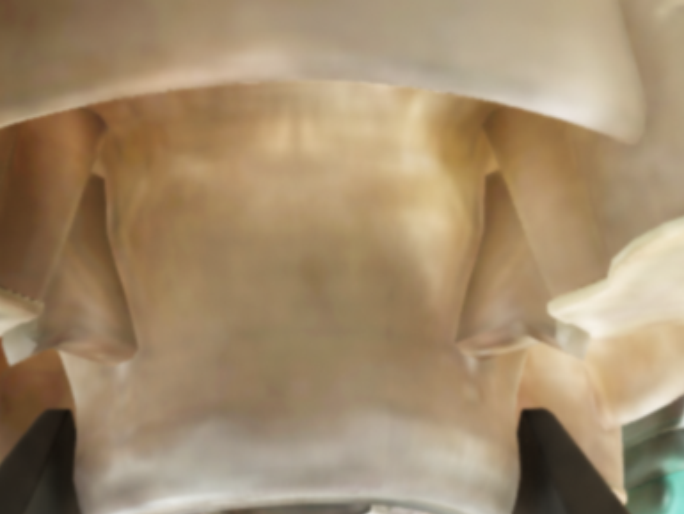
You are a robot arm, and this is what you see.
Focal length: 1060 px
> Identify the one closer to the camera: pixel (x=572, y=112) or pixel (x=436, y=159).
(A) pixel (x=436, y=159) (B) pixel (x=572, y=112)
B
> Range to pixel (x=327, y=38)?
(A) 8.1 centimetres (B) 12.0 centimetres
A
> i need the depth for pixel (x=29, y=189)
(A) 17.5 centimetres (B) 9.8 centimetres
B
